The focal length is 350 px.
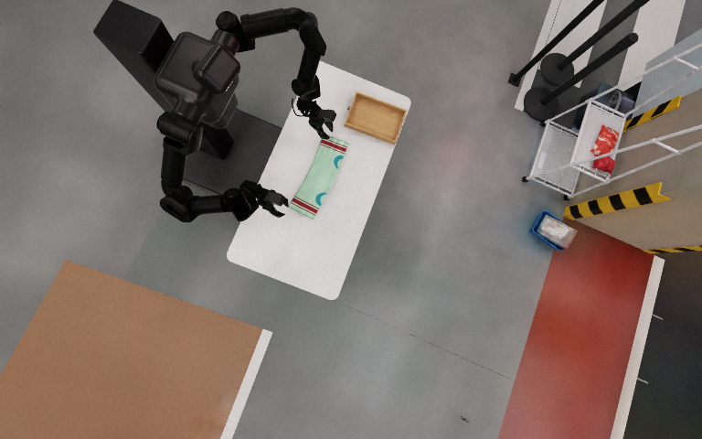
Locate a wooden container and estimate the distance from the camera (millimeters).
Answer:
[379, 121], 1963 millimeters

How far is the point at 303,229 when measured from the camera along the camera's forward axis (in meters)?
1.830

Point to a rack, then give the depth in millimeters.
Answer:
[572, 161], 2417 millimeters

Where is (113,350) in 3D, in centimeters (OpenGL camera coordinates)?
(-157.5, -87.1, -235.4)

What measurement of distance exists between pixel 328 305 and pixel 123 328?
4.526 ft

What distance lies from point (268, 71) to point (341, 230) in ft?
5.383

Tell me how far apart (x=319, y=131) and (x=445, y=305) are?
1.645 m

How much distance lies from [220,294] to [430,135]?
2000mm

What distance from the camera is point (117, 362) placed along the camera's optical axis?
2346mm

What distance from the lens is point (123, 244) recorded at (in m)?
2.464

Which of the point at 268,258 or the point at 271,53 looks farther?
the point at 271,53

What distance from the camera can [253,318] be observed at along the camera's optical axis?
248.8 centimetres

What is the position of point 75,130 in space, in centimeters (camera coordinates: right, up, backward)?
(-197.7, 63.9, -254.3)

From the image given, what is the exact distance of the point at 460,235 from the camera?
2.752 m

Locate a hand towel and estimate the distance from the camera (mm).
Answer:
(327, 160), 1891 mm

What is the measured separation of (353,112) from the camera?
1.955 metres

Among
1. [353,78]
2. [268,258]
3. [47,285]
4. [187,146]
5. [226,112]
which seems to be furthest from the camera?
[47,285]

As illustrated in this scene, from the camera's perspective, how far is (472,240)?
2758mm

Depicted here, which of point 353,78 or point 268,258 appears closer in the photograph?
point 268,258

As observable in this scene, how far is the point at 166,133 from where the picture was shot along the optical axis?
4.243 ft
